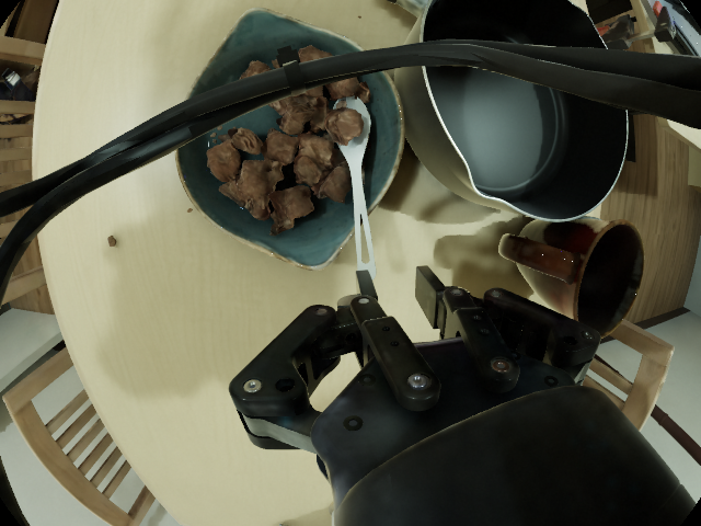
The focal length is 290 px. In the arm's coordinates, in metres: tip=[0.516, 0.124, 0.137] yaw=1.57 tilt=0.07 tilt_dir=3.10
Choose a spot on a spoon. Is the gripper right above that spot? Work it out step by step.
Spoon: at (359, 206)
Where the gripper would land: (371, 246)
Error right in the picture ≈ -0.012 m
Error up in the picture ≈ 0.041 m
Picture right, in the arm's axes = (cos(yaw), sin(yaw)) = (cos(1.57), sin(1.57)) = (0.001, 1.000)
Picture up, in the arm's axes = (-sin(yaw), cos(yaw)) = (-1.000, 0.001)
Move = error right × picture right + error up × picture up = -0.012 × (0.001, 1.000) + 0.041 × (-1.000, 0.001) = (-0.041, -0.012) m
New position = tip + move = (0.516, 0.124) + (-0.041, -0.012) = (0.475, 0.112) m
Length of the move = √((-0.041)² + (-0.012)²) = 0.043 m
Lined up (within 0.02 m)? 0.043 ≥ 0.02, so no
